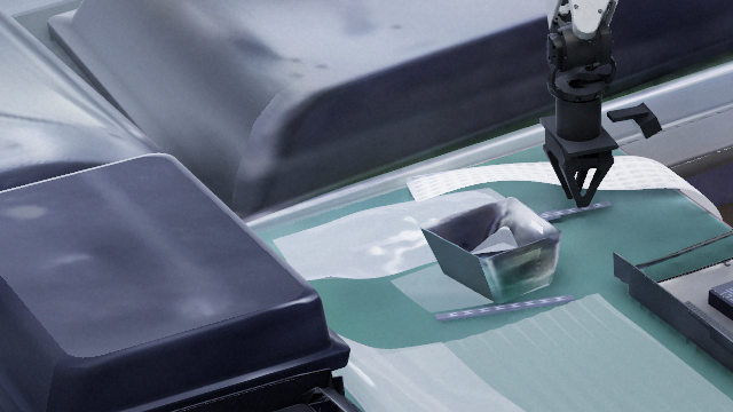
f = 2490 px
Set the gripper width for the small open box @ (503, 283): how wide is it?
0.15 m
